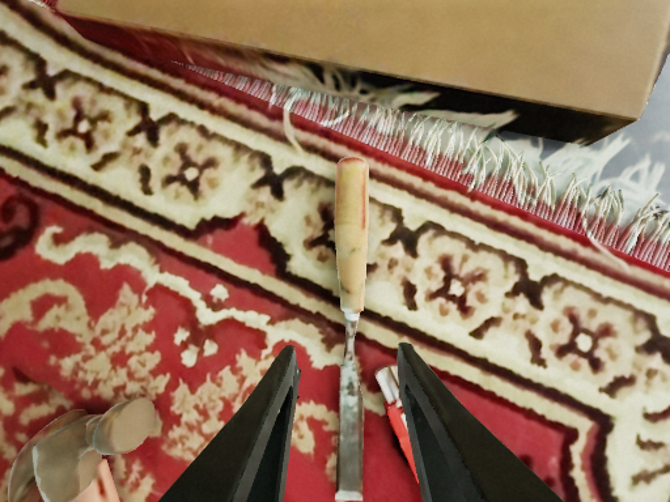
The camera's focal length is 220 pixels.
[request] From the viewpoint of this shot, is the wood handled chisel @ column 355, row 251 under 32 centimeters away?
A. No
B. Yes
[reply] B
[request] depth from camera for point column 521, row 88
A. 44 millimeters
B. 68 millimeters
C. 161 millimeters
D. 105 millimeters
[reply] C
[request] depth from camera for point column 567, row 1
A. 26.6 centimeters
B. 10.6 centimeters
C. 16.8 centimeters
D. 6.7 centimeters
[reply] C
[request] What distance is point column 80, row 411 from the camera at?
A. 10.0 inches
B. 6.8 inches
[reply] B
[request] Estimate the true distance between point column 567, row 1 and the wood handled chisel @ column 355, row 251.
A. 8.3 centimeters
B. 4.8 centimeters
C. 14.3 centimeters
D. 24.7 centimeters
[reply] D
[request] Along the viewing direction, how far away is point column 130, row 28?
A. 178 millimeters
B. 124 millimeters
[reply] A
